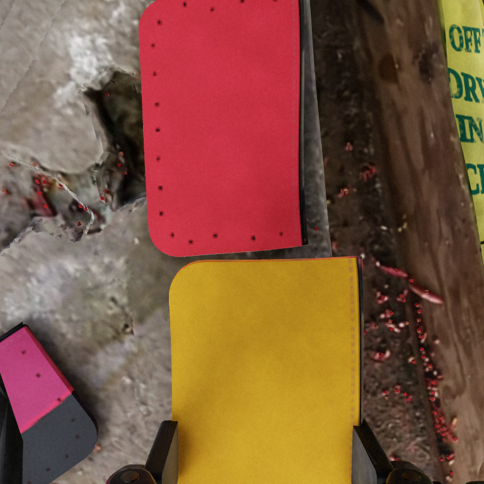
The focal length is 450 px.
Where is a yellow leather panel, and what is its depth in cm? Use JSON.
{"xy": [270, 406], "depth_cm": 16.4}
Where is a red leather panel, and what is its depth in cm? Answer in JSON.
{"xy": [210, 90], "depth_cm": 19.6}
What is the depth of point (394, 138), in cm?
23.3
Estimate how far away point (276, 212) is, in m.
0.199
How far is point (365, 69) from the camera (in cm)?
23.0
